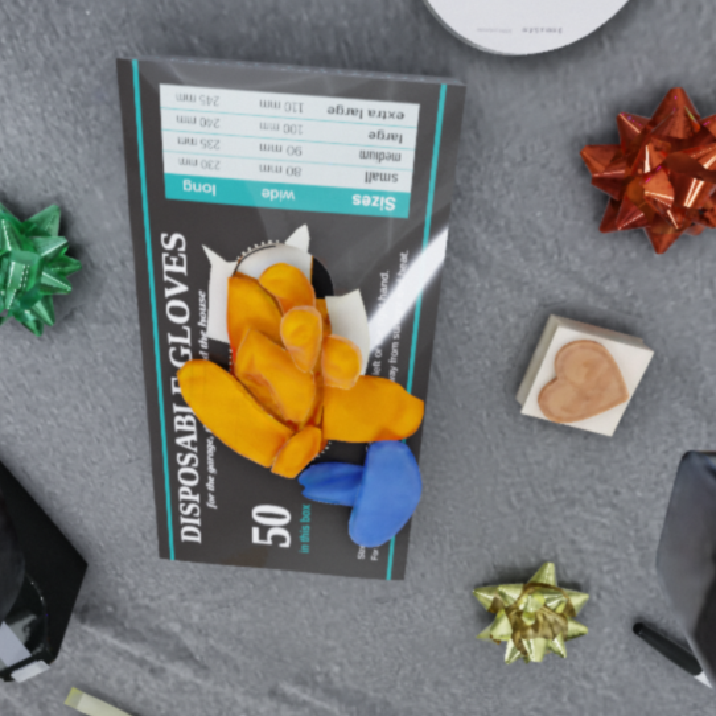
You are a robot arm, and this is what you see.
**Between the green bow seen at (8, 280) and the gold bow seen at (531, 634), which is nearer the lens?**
green bow

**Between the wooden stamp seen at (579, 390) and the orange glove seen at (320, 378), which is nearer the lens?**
orange glove

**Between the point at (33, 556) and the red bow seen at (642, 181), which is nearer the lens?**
red bow seen at (642, 181)

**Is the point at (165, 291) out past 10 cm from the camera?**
yep

